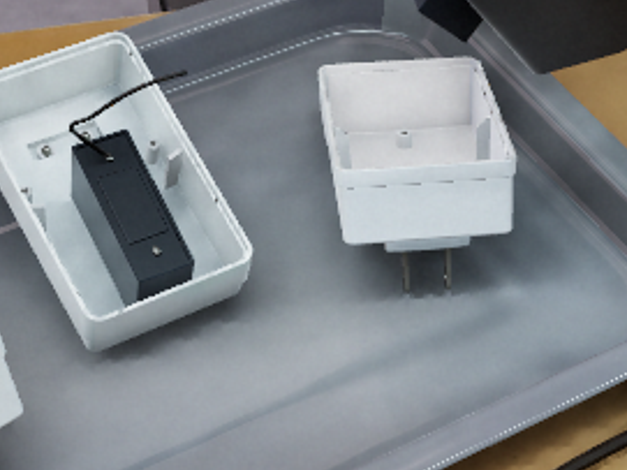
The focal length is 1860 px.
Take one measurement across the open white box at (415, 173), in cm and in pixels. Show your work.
Real span ~ 5.1 cm
Opposite edges: (335, 182), (515, 162)
Apparent span = sqrt((515 - 335)**2 + (182 - 162)**2) = 181 px
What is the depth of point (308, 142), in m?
0.606
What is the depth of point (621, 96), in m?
0.636
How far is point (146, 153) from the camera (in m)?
0.565
